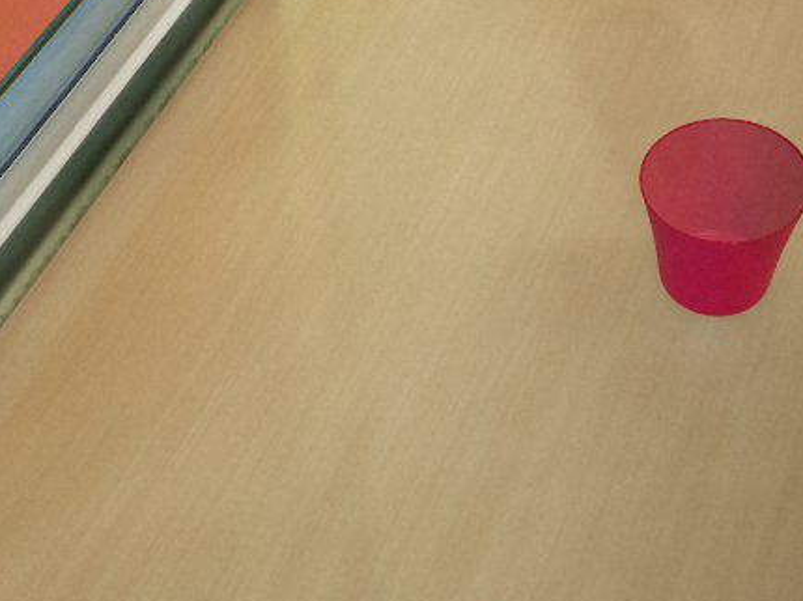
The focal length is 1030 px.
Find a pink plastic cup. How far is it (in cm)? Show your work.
Pixel: (740, 206)
Edge pixels: (670, 296), (753, 123)
Size in pixels = √((753 - 670)² + (296 - 123)²) = 192 px
Actual size ≈ 9.8 cm
Depth = focal length × actual size / size in pixels = 1030 × 9.8 / 192 = 52.6 cm
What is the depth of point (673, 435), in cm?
50.4
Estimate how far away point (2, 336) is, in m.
0.637
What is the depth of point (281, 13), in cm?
77.0
